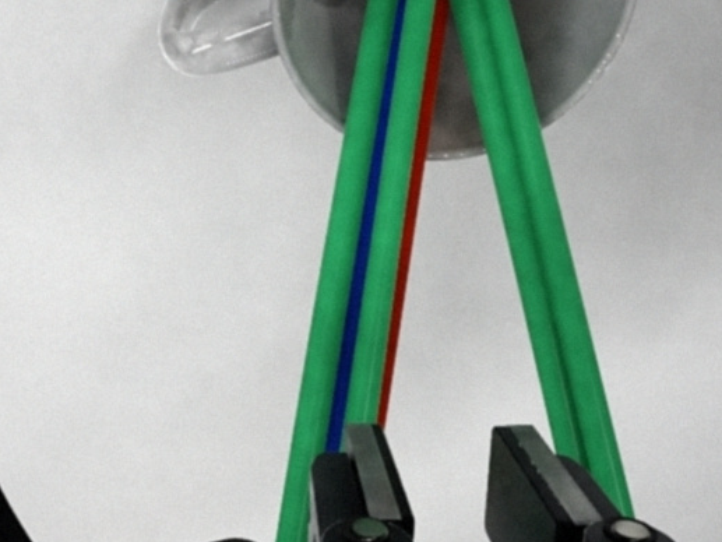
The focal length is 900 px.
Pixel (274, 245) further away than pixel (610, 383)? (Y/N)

N

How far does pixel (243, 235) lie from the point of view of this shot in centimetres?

39

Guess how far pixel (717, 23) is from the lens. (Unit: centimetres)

34

